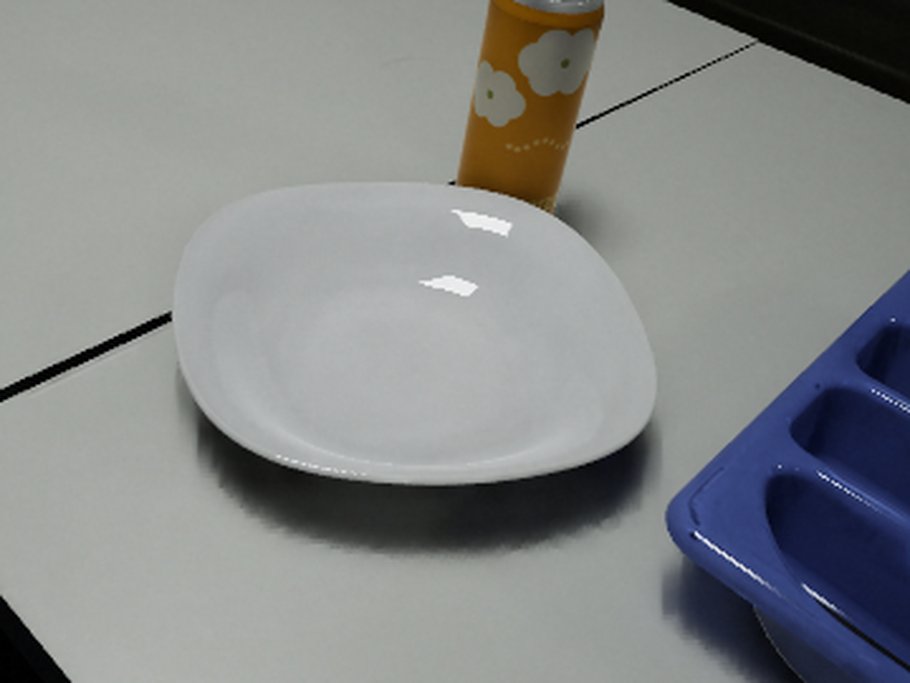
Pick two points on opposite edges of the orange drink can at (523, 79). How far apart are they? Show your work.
Real size ~ 5.5 cm
Edges: (478, 68), (583, 95)
Apparent size = sqrt((583 - 478)**2 + (95 - 68)**2) = 108 px
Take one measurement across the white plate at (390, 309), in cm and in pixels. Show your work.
Real size ~ 21.2 cm
Edges: (172, 333), (647, 333)
Apparent size = 647 - 172 = 475 px
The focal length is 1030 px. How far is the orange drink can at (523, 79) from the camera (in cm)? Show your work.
Distance = focal length * real size / apparent size = 1030 * 5.5 / 108 = 52.5 cm
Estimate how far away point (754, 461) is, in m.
0.40
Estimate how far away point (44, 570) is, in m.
0.38
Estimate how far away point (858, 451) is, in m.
0.45
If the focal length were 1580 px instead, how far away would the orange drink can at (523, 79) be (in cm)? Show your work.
Distance = focal length * real size / apparent size = 1580 * 5.5 / 108 = 80.5 cm
